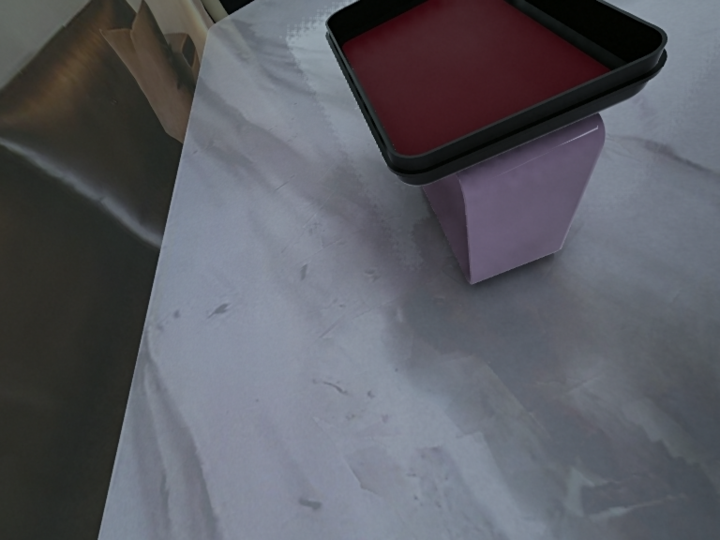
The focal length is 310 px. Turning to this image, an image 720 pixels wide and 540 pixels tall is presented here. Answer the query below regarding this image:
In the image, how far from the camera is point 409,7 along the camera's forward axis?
0.679ft

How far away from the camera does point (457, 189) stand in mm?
259

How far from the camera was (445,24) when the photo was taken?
18.4 cm

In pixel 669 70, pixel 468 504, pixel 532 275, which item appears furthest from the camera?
pixel 669 70

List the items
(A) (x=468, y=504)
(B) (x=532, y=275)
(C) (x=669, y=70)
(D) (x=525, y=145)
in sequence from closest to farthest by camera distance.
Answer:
(D) (x=525, y=145), (A) (x=468, y=504), (B) (x=532, y=275), (C) (x=669, y=70)

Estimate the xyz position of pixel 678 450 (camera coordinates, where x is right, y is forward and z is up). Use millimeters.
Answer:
(153, 147, -87)

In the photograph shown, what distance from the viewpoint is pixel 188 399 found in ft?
0.884

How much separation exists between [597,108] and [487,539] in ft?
0.681

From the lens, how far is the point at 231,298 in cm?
30.6

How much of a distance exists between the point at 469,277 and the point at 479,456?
0.111 m

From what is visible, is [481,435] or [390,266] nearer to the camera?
[481,435]

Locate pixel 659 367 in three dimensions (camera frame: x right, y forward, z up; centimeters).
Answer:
(16.0, 16.3, -5.2)

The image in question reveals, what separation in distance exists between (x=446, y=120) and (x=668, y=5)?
0.992 feet

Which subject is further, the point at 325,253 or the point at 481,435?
the point at 325,253

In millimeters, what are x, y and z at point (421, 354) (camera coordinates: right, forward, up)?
(43, 212, -59)

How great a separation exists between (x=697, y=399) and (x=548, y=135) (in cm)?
15.3

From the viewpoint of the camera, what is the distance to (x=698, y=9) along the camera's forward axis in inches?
9.93

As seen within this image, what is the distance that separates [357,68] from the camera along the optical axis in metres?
0.191

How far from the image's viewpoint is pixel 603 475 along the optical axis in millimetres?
153

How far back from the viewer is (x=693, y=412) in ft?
0.496

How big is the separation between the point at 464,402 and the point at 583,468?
0.063 m

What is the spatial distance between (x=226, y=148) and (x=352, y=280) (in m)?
0.323

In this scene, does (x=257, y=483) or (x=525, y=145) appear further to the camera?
(x=257, y=483)
